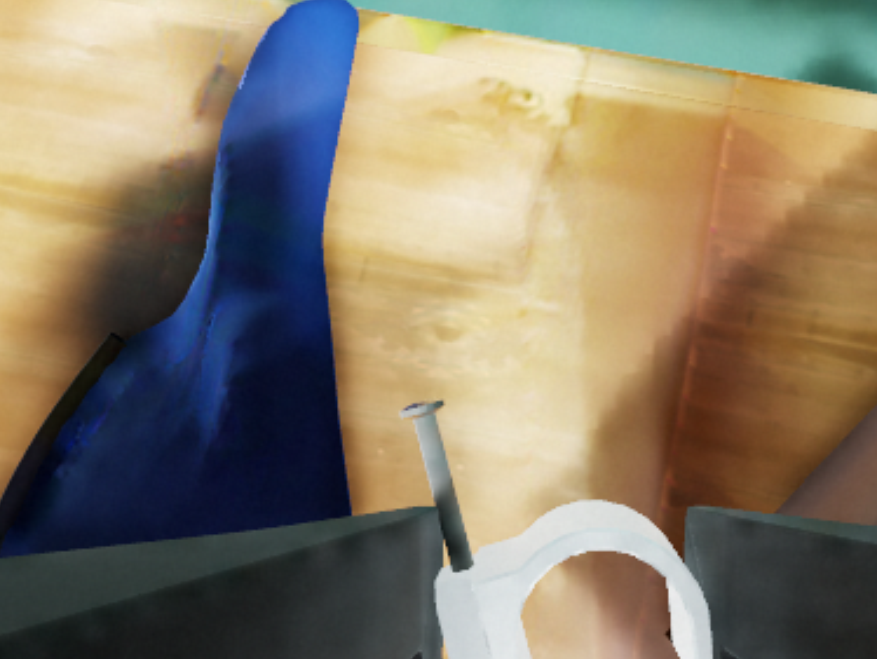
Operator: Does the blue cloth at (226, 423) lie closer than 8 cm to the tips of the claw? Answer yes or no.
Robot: No.
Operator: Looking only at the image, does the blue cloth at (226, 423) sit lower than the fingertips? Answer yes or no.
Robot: No.
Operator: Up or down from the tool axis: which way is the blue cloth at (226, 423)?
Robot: Down.
